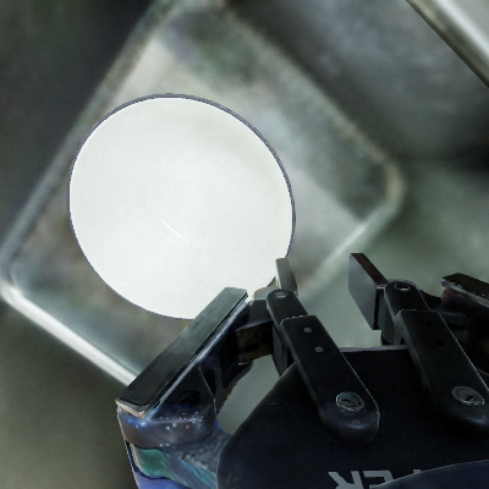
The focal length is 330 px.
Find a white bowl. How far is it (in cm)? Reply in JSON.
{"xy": [137, 221], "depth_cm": 27.6}
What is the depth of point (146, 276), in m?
0.27
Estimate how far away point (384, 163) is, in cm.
28.4
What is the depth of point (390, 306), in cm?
11.5
